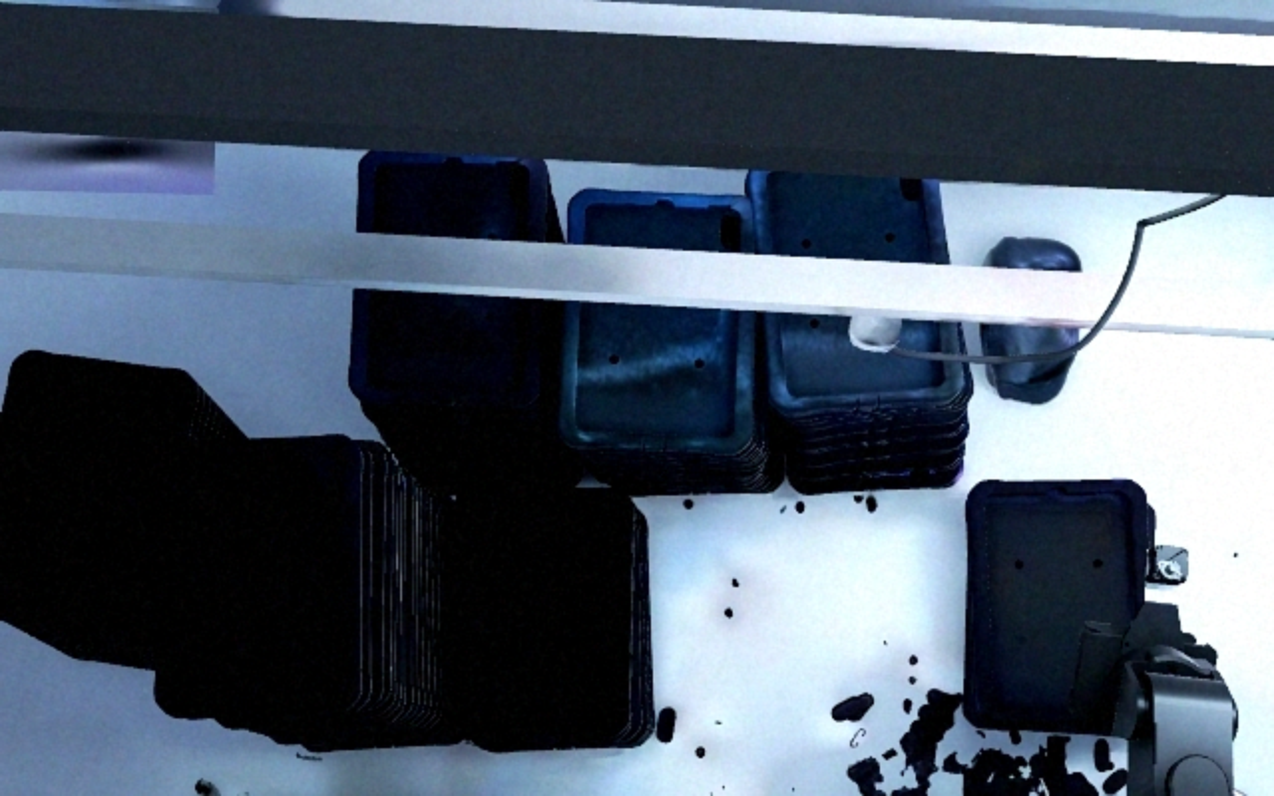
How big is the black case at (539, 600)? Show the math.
True size ≈ 20.3 cm
Edge pixels: (537, 735), (542, 487)
Apparent size = √((542 - 537)² + (735 - 487)²) = 248 px
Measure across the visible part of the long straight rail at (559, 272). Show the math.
True size ≈ 3.9 cm
Edge pixels: (558, 300), (561, 245)
Apparent size = √((561 - 558)² + (300 - 245)²) = 55 px
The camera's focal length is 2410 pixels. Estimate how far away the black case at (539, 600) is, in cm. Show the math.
Depth = focal length · true size / apparent size = 2410 · 20.3 / 248 = 197.3 cm
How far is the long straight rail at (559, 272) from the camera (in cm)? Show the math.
Depth = focal length · true size / apparent size = 2410 · 3.9 / 55 = 170.9 cm
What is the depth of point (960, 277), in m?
1.694
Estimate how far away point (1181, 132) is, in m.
1.256
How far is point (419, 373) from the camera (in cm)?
185.7
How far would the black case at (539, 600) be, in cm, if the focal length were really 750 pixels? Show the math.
Depth = focal length · true size / apparent size = 750 · 20.3 / 248 = 61.4 cm
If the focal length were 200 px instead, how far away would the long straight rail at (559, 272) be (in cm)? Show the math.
Depth = focal length · true size / apparent size = 200 · 3.9 / 55 = 14.2 cm
